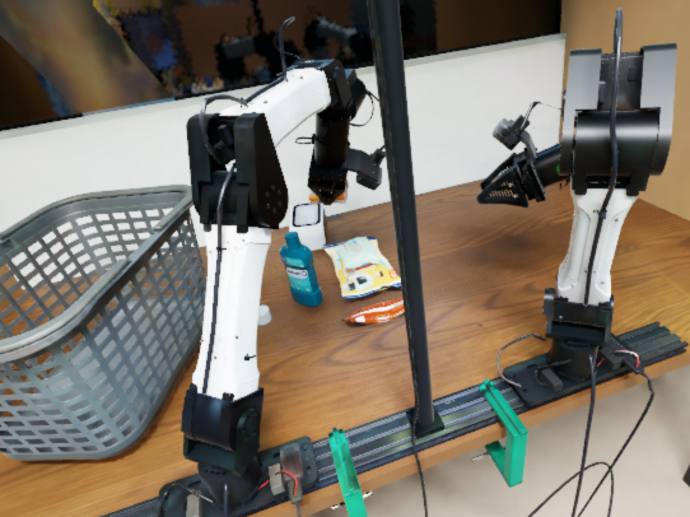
In terms of depth, which comes first from the camera: point (255, 228) or point (438, 22)?
point (255, 228)
How much distance separates the camera from the red snack bar packet at (372, 316) in inches?
32.1in
Looking from the camera, how much further away is the teal mouthwash bottle at (309, 289) than the gray plastic basket at (102, 399) in inches?
11.2in
Which is more close to camera, point (490, 228) or point (144, 326)?
point (144, 326)
If I'm looking through this camera, how far away is point (451, 369) in inches?
27.4in
What's the distance to point (153, 8) from the camera position in inches?
38.3in
